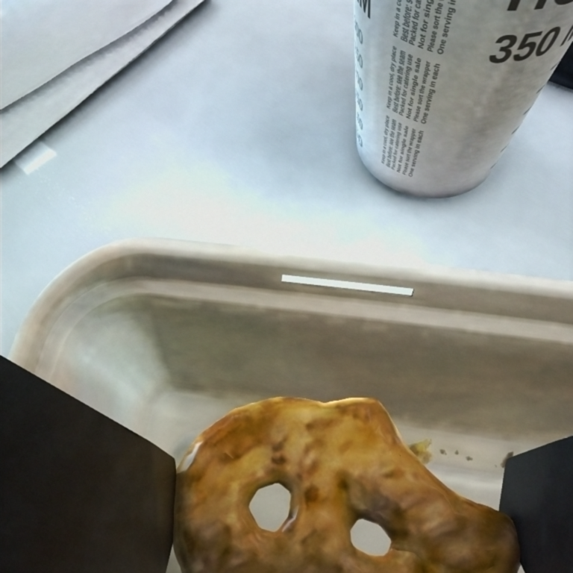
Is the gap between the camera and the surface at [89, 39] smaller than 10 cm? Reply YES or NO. NO
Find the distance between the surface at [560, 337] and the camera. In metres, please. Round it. About 0.15 m.
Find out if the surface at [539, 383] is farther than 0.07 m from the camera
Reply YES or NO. YES
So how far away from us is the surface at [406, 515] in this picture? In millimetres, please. It's about 96 mm away.
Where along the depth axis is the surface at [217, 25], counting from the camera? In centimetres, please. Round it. It's roughly 30 cm from the lens.
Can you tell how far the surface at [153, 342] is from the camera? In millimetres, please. The camera is 171 mm from the surface at [153, 342].
